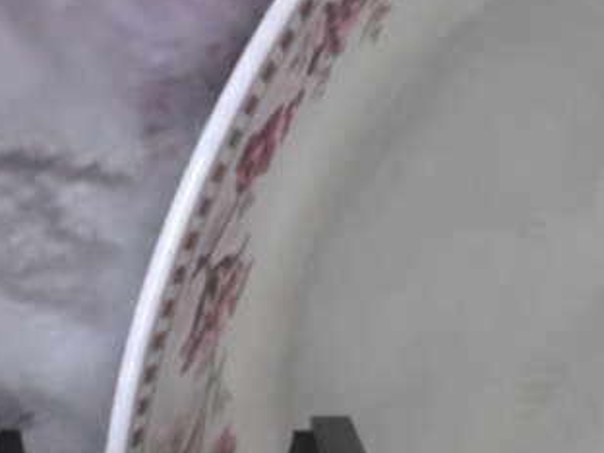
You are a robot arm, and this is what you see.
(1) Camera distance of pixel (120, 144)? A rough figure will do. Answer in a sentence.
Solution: Relative to the camera, pixel (120, 144) sits at a depth of 9cm.
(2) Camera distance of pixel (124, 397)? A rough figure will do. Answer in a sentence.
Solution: Relative to the camera, pixel (124, 397) sits at a depth of 6cm.
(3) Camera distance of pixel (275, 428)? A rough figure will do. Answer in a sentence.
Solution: Relative to the camera, pixel (275, 428) sits at a depth of 11cm.
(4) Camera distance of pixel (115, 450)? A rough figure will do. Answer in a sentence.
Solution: Relative to the camera, pixel (115, 450) sits at a depth of 7cm.
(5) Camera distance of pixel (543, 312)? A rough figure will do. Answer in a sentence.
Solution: Relative to the camera, pixel (543, 312) sits at a depth of 15cm.
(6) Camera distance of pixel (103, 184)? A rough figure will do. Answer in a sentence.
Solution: Relative to the camera, pixel (103, 184) sits at a depth of 9cm.
